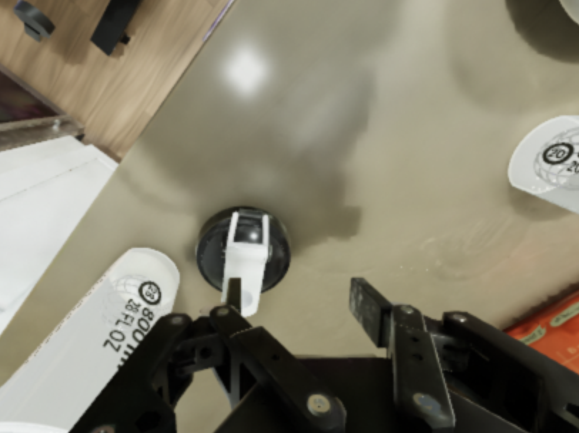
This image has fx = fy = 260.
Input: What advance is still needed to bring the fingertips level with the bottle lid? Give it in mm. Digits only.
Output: 58
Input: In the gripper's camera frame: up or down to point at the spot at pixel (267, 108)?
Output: up
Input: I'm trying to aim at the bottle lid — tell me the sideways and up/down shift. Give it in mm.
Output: 20 to the left, 2 up
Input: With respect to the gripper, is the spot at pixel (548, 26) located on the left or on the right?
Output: right
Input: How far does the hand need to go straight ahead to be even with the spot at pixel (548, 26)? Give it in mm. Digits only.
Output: 60
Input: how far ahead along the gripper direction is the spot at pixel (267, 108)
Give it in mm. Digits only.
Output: 76
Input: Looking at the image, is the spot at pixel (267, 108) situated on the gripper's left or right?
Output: left
